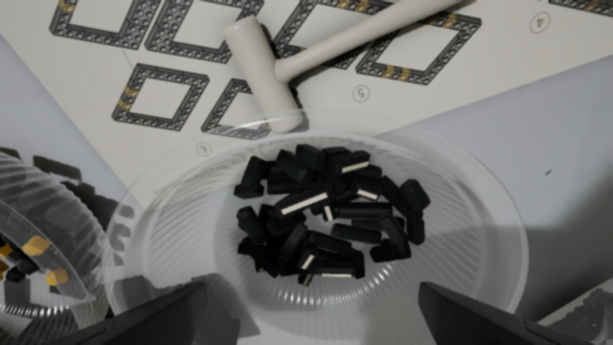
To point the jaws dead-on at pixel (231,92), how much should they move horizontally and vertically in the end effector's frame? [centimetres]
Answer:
left 3.8 centimetres, up 7.8 centimetres
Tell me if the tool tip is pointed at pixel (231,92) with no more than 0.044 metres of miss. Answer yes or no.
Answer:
no
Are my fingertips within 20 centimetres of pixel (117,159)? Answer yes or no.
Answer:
yes
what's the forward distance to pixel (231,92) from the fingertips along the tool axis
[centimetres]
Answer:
~3.9 centimetres
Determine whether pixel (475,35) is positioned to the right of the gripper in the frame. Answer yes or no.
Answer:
yes
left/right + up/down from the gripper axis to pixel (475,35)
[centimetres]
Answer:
right 7.1 centimetres, up 10.2 centimetres
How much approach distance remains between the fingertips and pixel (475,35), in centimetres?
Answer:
~3.4 centimetres
